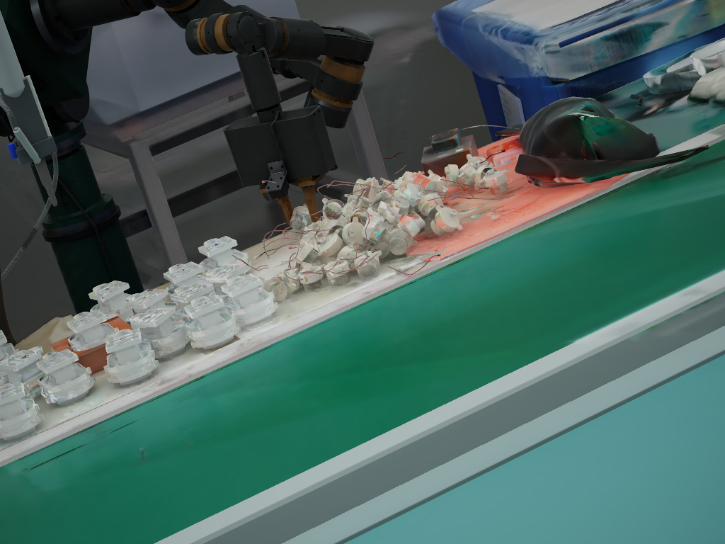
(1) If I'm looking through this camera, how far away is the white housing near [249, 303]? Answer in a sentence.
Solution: The camera sees the white housing near [249, 303] at a depth of 2.66 meters.
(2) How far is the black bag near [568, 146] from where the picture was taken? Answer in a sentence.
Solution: The depth of the black bag near [568, 146] is 2.80 meters.
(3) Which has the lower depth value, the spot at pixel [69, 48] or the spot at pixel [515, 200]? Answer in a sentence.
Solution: Looking at the spot at pixel [69, 48] and the spot at pixel [515, 200], what sits nearer the lens is the spot at pixel [515, 200].
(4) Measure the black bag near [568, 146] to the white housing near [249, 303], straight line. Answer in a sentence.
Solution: Measured in 3D, the distance from the black bag near [568, 146] to the white housing near [249, 303] is 0.49 meters.
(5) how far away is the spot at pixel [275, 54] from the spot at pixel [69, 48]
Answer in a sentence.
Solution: The distance from the spot at pixel [69, 48] to the spot at pixel [275, 54] is 0.54 meters.
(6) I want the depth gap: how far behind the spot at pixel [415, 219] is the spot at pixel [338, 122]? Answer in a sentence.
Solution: Compared with the spot at pixel [415, 219], the spot at pixel [338, 122] is farther from the lens by 0.42 meters.
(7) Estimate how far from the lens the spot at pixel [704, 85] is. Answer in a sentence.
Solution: The camera's distance to the spot at pixel [704, 85] comes out to 2.99 meters.
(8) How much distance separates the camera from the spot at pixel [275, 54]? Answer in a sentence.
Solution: The photo places the spot at pixel [275, 54] at a depth of 2.98 meters.
